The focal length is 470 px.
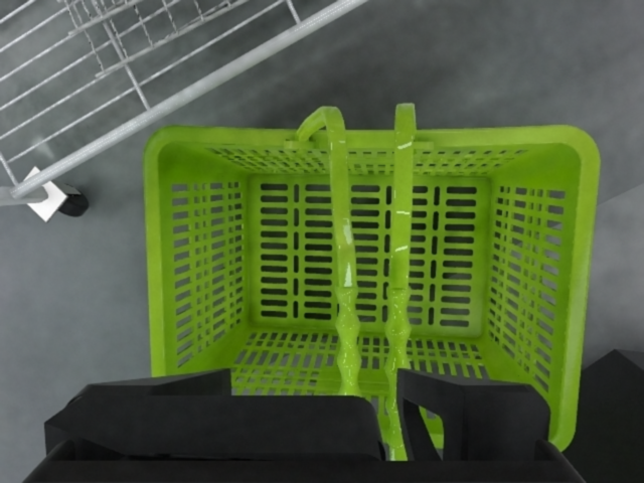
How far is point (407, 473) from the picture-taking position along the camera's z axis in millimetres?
81

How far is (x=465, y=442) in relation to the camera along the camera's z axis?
0.358 feet

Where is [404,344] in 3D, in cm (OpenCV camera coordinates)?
(3.8, 4.8, 21.9)

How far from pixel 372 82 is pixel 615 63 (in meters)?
0.251

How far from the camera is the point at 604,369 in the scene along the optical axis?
1.559 ft

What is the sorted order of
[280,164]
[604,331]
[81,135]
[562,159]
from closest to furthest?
1. [562,159]
2. [280,164]
3. [604,331]
4. [81,135]

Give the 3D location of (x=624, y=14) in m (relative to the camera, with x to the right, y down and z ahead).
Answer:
(0.309, -0.232, 0.479)

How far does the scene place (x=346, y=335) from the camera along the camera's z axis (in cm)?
22.7

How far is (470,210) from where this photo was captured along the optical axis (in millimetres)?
521

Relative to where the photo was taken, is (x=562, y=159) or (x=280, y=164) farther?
(x=280, y=164)

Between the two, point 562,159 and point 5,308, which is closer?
point 562,159

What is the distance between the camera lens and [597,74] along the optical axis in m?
0.490

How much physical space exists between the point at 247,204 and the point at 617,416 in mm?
424

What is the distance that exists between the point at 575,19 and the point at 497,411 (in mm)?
514

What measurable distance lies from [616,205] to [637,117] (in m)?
0.094

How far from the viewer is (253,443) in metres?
0.092

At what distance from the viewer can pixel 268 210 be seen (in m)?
0.556
